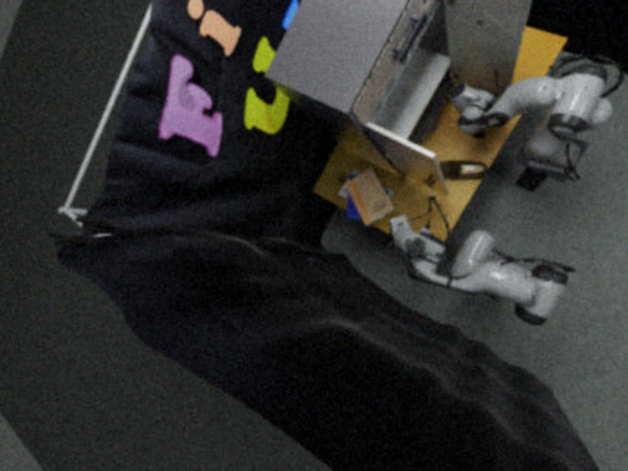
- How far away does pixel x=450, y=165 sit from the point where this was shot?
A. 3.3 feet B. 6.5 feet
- B
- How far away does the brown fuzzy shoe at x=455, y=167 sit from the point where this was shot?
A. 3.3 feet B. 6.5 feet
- B
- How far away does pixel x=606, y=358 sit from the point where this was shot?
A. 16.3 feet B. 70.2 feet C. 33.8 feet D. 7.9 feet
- D
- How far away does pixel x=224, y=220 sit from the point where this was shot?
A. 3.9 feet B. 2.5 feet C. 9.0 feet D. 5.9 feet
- D
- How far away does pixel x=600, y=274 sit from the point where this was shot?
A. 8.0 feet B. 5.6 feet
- A
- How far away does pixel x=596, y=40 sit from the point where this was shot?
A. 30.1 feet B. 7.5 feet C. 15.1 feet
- B
